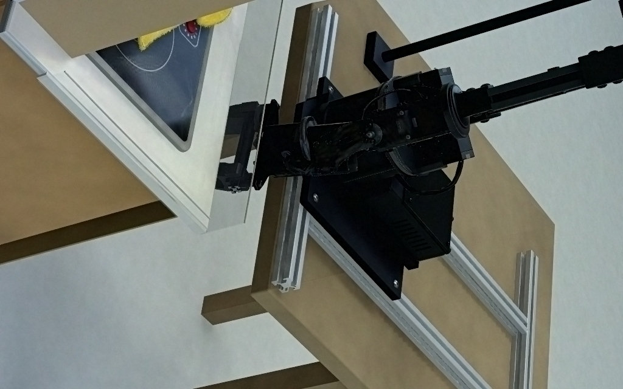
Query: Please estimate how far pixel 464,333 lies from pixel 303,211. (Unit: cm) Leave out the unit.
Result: 36
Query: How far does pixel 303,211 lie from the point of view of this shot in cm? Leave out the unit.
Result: 177
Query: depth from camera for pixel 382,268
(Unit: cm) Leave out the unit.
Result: 185
